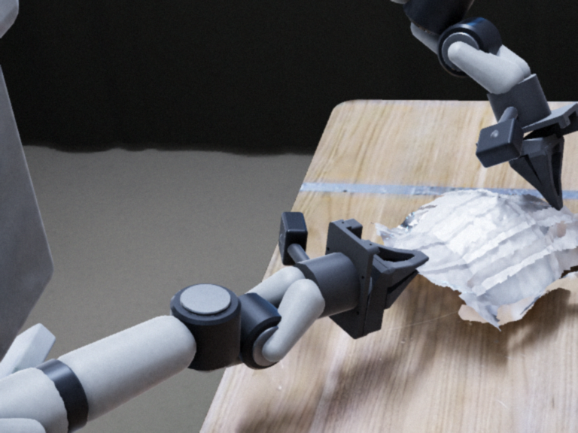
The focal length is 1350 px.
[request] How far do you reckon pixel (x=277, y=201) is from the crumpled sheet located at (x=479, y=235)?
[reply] 1.83 meters.
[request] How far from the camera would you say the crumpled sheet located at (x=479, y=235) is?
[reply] 1.38 meters.
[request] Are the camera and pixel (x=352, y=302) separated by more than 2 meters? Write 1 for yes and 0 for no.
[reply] 0
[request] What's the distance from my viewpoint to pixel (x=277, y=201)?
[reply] 3.19 meters.
